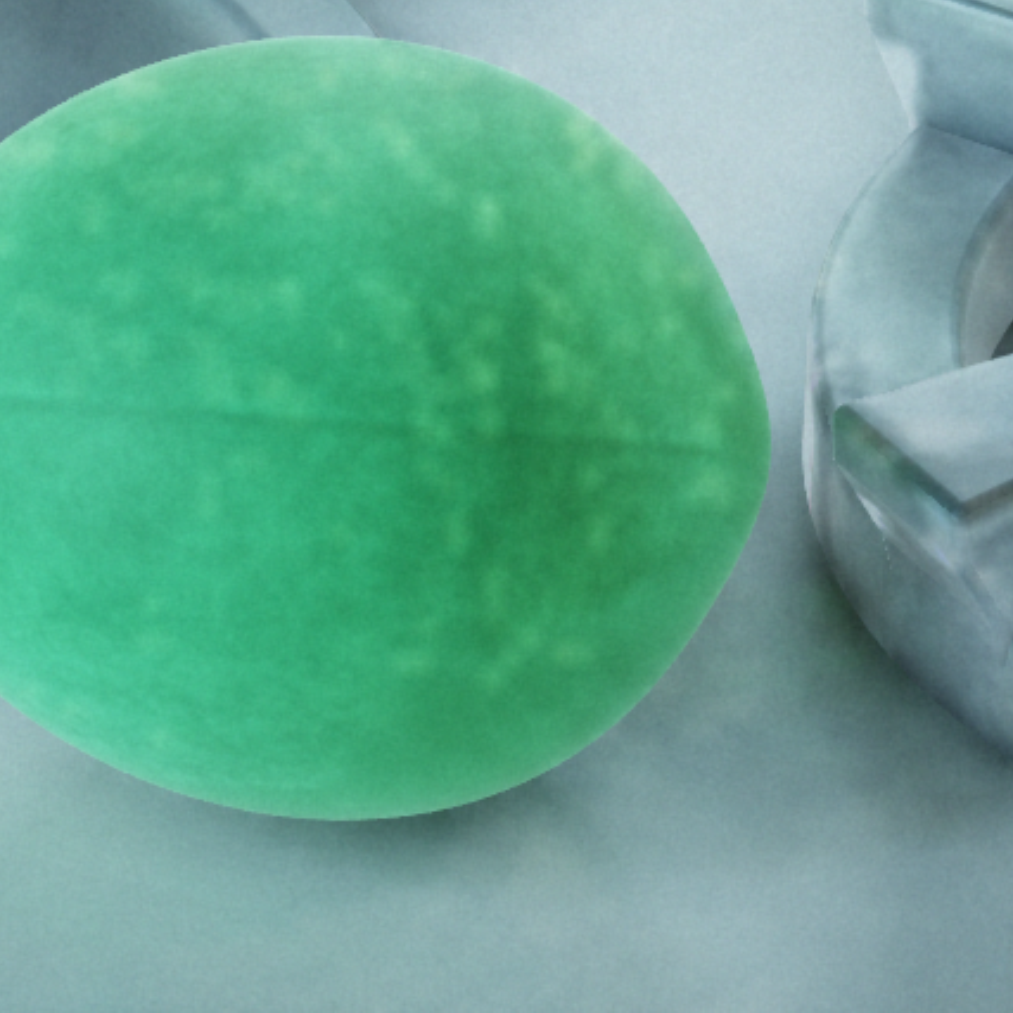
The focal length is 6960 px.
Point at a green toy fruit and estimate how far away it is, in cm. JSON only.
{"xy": [231, 432], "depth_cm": 52.3}
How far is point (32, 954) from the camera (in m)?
0.549
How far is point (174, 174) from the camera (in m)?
0.532
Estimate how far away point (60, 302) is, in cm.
53.1
